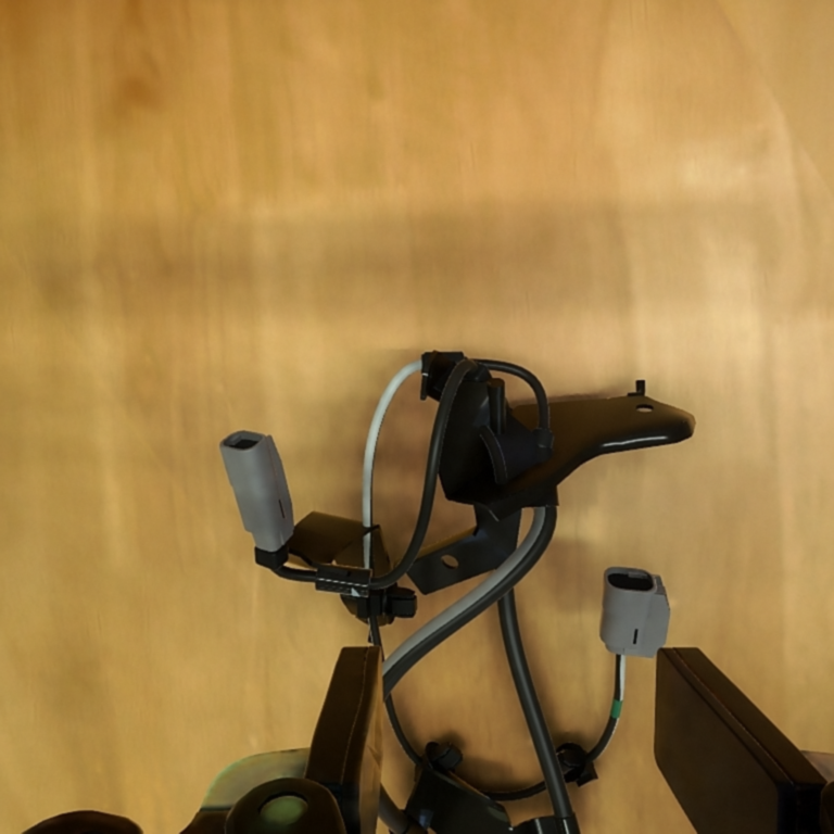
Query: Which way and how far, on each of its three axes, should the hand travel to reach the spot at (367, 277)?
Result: 4.0 centimetres to the left, then 9.5 centimetres up, then 18.6 centimetres forward
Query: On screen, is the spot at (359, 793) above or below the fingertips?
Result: below
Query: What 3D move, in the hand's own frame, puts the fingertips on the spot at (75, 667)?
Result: 18.3 centimetres to the left, then 9.0 centimetres down, then 18.7 centimetres forward
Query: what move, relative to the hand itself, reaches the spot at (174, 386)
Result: 13.2 centimetres to the left, then 4.6 centimetres up, then 19.1 centimetres forward
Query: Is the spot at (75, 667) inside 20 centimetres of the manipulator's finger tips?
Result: no
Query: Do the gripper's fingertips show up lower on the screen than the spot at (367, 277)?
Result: yes
